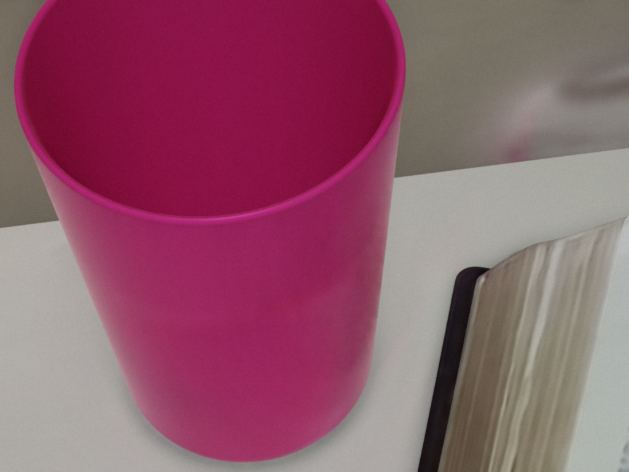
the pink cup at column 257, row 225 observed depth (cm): 27.4
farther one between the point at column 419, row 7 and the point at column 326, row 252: point at column 419, row 7
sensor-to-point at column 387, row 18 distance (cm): 30.1
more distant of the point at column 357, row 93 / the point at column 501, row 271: point at column 501, row 271
